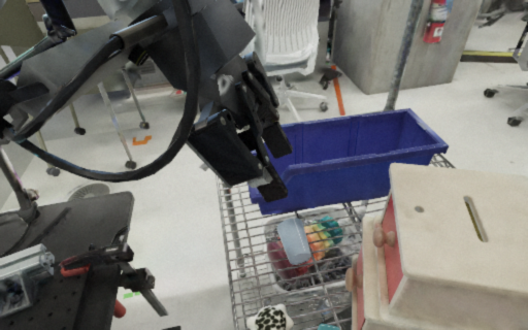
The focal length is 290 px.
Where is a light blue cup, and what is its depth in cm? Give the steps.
Position in the image: (292, 230)
Endpoints: (287, 218), (300, 263)
Apparent size = sqrt((300 - 287)**2 + (263 - 218)**2) = 47 px
Real size ~ 7.9 cm
Depth = focal length * real size / apparent size = 290 * 7.9 / 47 = 48.7 cm
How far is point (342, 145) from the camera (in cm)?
64.4
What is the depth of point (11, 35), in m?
1.46
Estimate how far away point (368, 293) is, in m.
0.35
